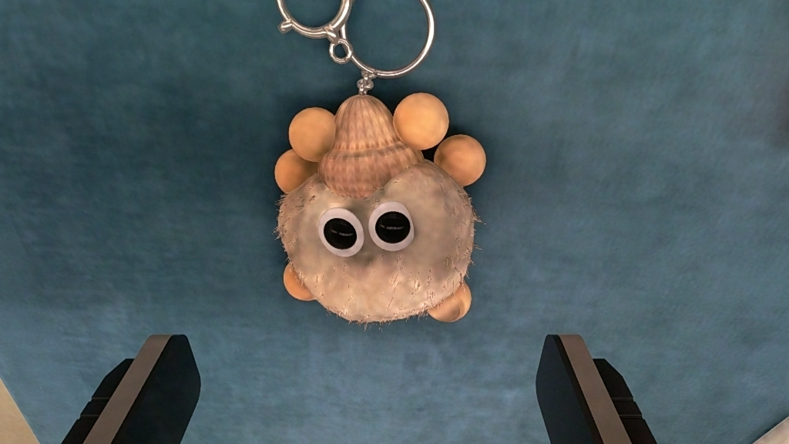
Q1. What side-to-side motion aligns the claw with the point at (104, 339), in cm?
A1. 12.7 cm left.

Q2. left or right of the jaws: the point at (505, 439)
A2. Right.

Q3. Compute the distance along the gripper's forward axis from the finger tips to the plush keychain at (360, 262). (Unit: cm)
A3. 3.5 cm.

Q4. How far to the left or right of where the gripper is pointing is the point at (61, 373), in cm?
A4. 15.6 cm left.

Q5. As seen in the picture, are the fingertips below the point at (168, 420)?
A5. No.

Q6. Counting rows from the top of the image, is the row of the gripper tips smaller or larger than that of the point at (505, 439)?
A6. Smaller.

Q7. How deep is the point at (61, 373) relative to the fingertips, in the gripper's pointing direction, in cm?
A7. 6.8 cm.

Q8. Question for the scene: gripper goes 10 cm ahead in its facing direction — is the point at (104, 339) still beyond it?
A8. No.

